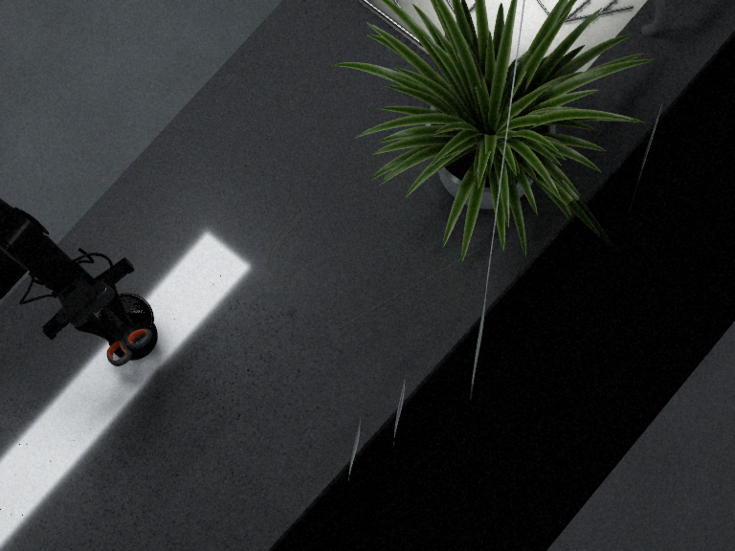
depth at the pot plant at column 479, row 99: 354 centimetres
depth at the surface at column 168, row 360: 363 centimetres
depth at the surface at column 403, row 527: 440 centimetres
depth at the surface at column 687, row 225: 459 centimetres
